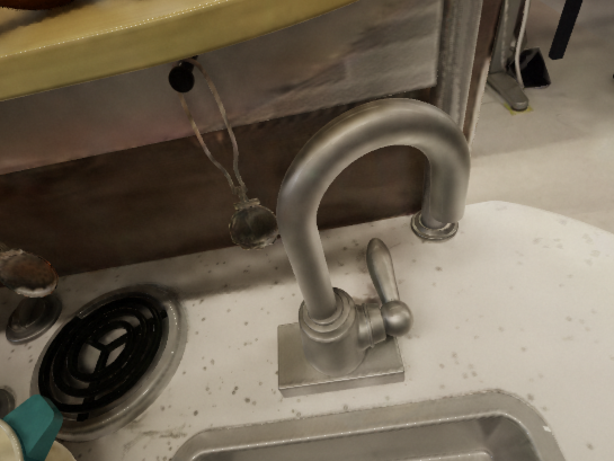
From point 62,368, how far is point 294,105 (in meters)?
0.29

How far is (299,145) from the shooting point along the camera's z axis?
0.29 meters

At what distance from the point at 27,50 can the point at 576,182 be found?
135.6cm

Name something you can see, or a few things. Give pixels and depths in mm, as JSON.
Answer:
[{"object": "faucet", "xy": [354, 360], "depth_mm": 230}, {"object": "hanging ladle", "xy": [246, 229], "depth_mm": 273}, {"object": "tap lever", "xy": [392, 321], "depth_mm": 227}, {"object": "tap spout", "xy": [357, 131], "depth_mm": 131}, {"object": "hanging utensil", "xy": [7, 266], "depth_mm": 284}]

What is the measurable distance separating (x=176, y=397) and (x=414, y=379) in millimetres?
183

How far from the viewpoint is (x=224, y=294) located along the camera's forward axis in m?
0.33

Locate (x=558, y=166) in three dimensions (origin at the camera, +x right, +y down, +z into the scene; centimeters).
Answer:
(83.7, -21.3, 113.3)

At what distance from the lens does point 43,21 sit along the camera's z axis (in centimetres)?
9.6

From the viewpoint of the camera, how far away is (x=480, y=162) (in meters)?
1.21

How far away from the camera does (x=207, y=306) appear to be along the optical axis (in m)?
0.32

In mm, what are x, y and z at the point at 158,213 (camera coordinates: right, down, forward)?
(-144, -16, 336)

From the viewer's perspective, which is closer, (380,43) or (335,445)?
(380,43)

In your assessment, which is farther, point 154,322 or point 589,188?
point 589,188

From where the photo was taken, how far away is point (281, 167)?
306 mm

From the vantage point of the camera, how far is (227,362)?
283 millimetres

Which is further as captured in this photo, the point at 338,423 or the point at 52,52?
the point at 338,423

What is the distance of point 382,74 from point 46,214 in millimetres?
323

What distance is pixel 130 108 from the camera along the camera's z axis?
0.745 feet
